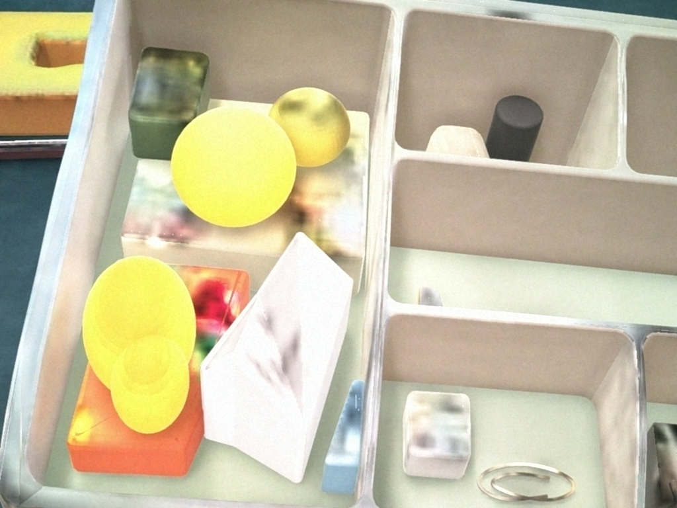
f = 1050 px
Input: How far is the white packet at pixel (282, 353) from where the picture was taken, in meters? Tell me briefly.
Output: About 0.258 metres from the camera.
Input: What's the depth to the yellow toy fruit at pixel (229, 190), in meters? Tell me briefly.
Output: The depth is 0.269 metres.
Input: Guess how far the paper clip at pixel (544, 499) is from the lens. Answer in meters. Tell me briefly.
Output: The paper clip at pixel (544, 499) sits about 0.265 metres away.
Input: So how far away from us is the white die at pixel (427, 427) in this picture, in meters? Tell me briefly.
Output: Its depth is about 0.263 metres.
Input: Let me know how far beyond the point at (260, 168) the point at (505, 146) sits along the viewing direction. Answer in meters. Tell me briefly.
Output: I'd say 0.050 metres.
Input: how far away is the white packet at pixel (282, 353) from the yellow toy fruit at pixel (229, 190)
Answer in meters. Tell me briefly.
Output: Approximately 0.045 metres.
